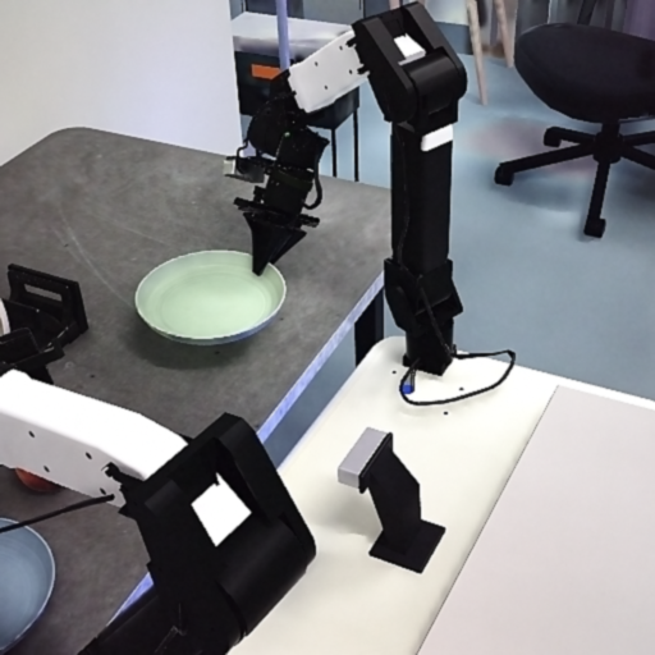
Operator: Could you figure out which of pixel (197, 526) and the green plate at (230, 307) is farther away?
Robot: the green plate at (230, 307)
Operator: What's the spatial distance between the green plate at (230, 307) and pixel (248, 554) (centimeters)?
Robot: approx. 74.4 cm
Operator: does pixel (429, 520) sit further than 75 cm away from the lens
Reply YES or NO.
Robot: YES
